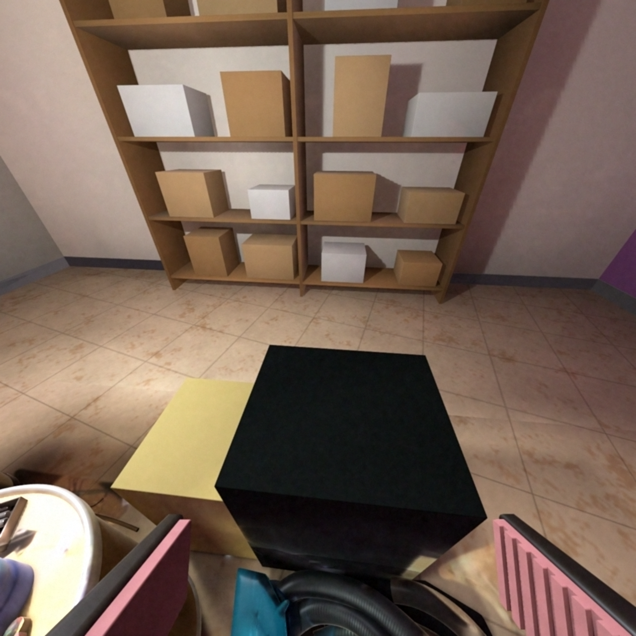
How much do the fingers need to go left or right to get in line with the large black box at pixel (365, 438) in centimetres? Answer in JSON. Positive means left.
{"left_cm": -8.7}
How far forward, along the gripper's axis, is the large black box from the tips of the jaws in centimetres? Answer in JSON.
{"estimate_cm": 41.2}
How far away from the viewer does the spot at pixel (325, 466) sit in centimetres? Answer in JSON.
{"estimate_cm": 42.9}
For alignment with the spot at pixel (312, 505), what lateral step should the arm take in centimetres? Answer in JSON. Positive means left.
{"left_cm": 1.6}
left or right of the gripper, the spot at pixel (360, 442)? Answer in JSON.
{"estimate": "right"}
